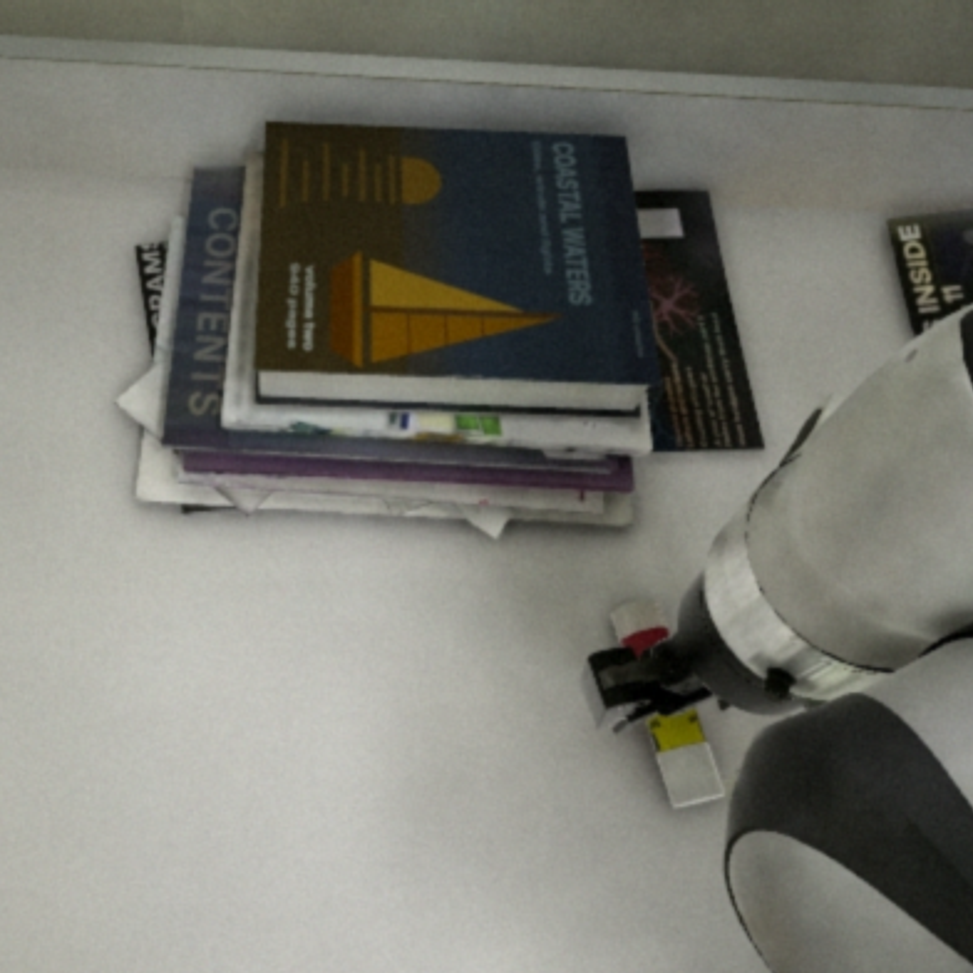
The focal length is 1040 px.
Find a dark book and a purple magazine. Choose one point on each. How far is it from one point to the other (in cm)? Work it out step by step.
Dark book: pixel (529, 227), depth ≈ 65.2 cm
Purple magazine: pixel (619, 480), depth ≈ 64.3 cm
Offset in the image plane ≈ 16.8 cm
Depth offset = 65.2 - 64.3 = 0.9 cm
Straight-line distance = sqrt(offset in the image plane^2 + depth offset^2) = sqrt(16.8^2 + 0.9^2) = 16.8 cm
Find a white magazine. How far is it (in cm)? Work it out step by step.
Location: (378, 490)
Opposite edges: (196, 474), (602, 503)
Size in pixels = sqrt((602 - 196)^2 + (503 - 474)^2) = 407 px
Physical size ≈ 25.1 cm
Distance from the camera = focal length * physical size / size in pixels = 1040 * 25.1 / 407 = 64.1 cm
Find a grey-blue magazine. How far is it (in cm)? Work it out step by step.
Location: (408, 450)
Opposite edges: (228, 439), (617, 459)
Size in pixels = sqrt((617 - 228)^2 + (459 - 439)^2) = 390 px
Physical size ≈ 23.9 cm
Distance from the camera = focal length * physical size / size in pixels = 1040 * 23.9 / 390 = 63.7 cm
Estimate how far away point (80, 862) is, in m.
0.562
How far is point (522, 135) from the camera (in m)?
0.684
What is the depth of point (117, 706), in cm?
59.8
